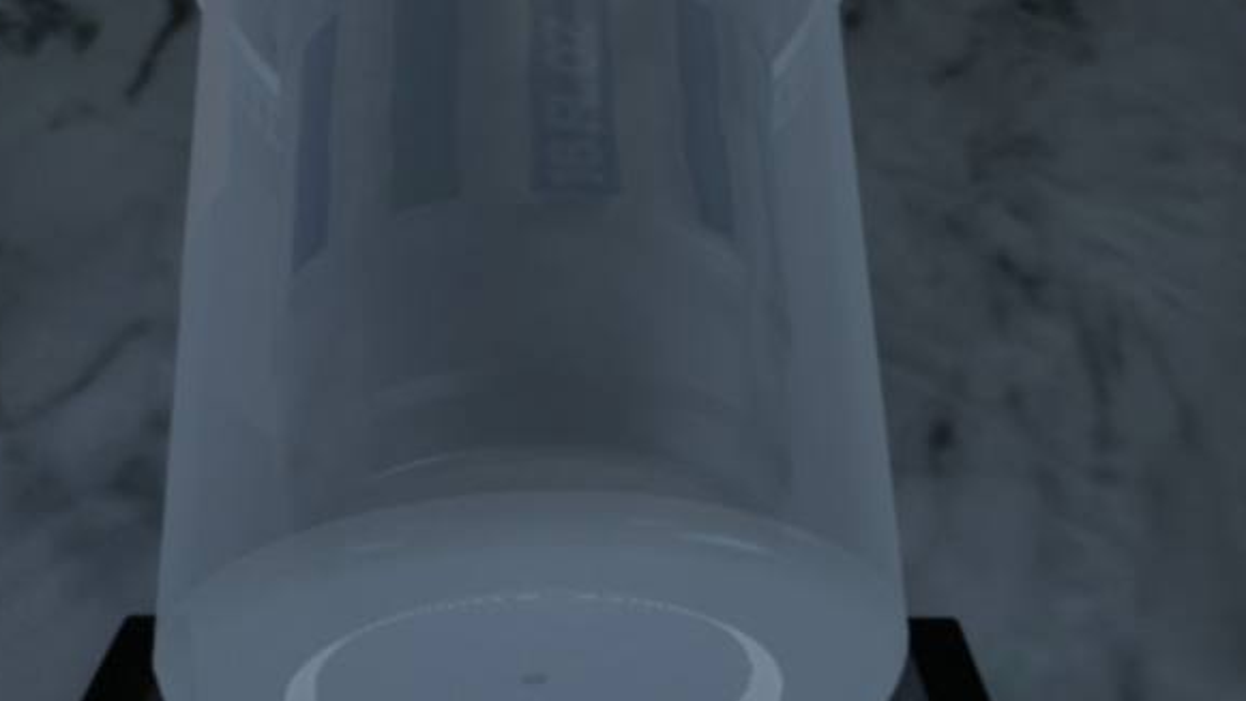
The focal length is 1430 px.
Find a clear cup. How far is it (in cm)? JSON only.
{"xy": [453, 577], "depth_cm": 13.8}
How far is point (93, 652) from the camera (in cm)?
23.3
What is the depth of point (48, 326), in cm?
27.1
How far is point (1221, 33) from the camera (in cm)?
32.2
